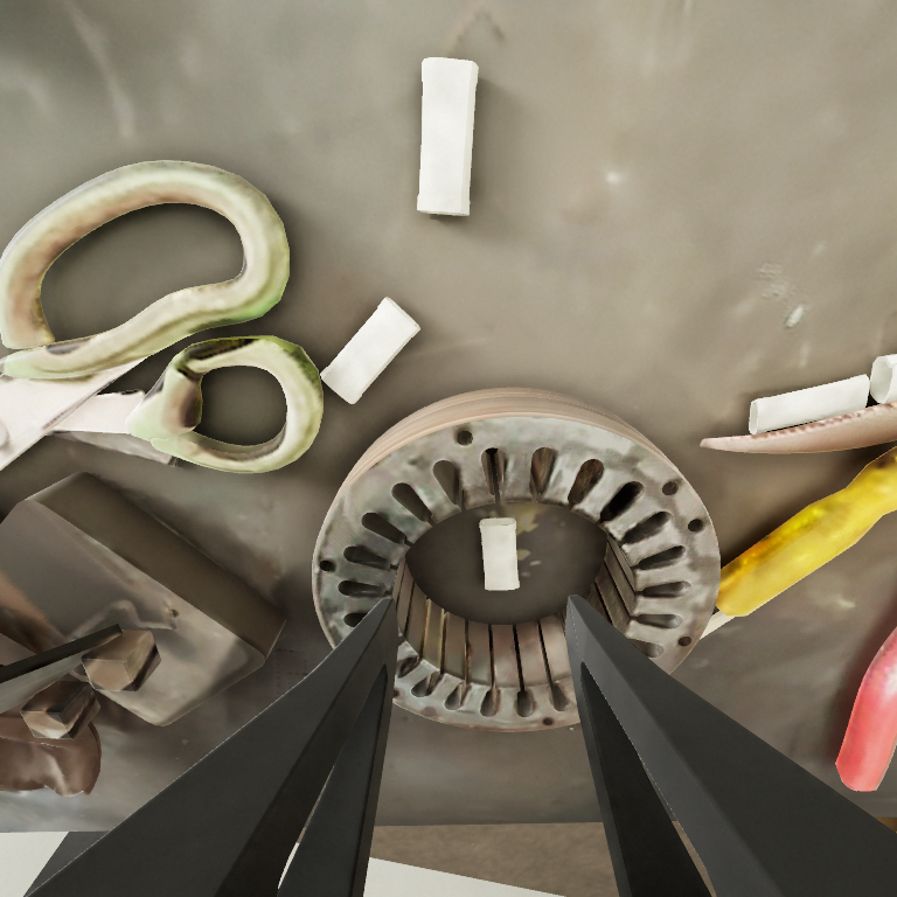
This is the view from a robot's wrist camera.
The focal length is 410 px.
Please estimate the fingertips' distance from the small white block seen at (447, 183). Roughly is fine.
11 cm
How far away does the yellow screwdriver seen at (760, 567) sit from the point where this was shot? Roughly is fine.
14 cm
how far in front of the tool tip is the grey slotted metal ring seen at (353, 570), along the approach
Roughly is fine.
2 cm
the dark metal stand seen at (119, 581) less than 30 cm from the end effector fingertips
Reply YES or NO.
YES
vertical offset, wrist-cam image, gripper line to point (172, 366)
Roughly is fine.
6 cm up
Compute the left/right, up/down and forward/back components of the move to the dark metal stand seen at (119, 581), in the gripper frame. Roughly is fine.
13 cm left, 2 cm down, 3 cm forward
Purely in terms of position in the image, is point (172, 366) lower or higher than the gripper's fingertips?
higher
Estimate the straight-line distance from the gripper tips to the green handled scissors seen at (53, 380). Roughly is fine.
15 cm
